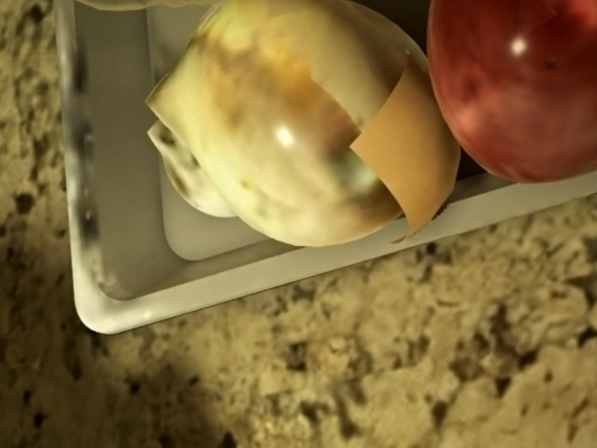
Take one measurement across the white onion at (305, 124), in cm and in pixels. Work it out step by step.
Real span ≈ 7.8 cm
Edges: (219, 194), (412, 39)
Apparent span = √((412 - 219)² + (194 - 39)²) = 248 px
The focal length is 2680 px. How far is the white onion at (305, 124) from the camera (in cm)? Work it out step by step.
Depth = focal length × real span / apparent span = 2680 × 7.8 / 248 = 84.3 cm
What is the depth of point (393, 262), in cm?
87.6
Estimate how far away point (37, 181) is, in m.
0.981
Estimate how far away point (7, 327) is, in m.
0.975
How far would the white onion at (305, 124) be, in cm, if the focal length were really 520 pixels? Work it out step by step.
Depth = focal length × real span / apparent span = 520 × 7.8 / 248 = 16.4 cm
